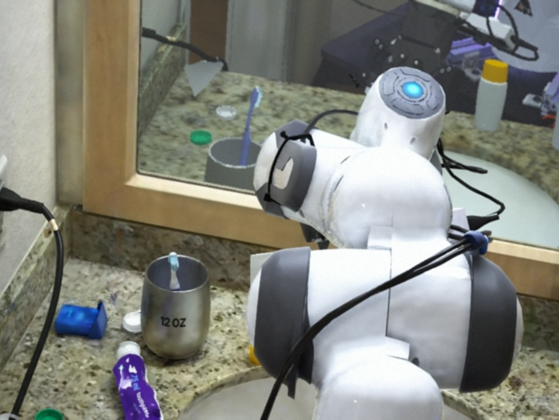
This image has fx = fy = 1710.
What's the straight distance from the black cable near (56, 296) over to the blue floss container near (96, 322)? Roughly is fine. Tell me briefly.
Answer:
Just about 0.2 m.
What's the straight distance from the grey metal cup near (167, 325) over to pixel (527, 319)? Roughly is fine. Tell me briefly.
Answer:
Just about 0.5 m.
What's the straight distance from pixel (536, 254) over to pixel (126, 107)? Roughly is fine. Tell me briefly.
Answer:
Just about 0.5 m.
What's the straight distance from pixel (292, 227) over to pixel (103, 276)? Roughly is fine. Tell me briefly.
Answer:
Just about 0.3 m.
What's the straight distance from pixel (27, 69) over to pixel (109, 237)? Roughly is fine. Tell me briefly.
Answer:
Just about 0.3 m.
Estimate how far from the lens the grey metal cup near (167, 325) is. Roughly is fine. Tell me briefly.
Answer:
2.1 m or so.
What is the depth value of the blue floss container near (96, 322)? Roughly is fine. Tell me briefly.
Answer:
Estimated at 2.1 m.
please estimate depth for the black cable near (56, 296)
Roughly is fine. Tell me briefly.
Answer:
That's 2.0 m.
